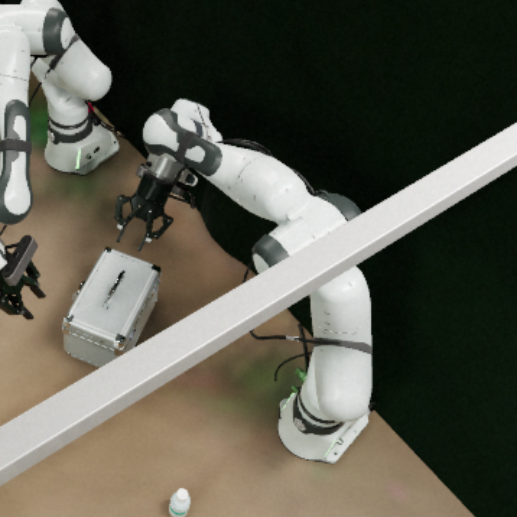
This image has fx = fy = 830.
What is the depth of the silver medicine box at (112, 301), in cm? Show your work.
Real span ≈ 28.4 cm
Edge pixels: (83, 360), (135, 257)
Span in the image = sqrt((135 - 83)^2 + (360 - 257)^2) = 115 px
Distance from the camera = focal length * real span / span in the image = 830 * 28.4 / 115 = 205.0 cm
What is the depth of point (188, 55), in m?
2.085
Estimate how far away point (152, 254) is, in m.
2.269
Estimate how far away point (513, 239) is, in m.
1.482
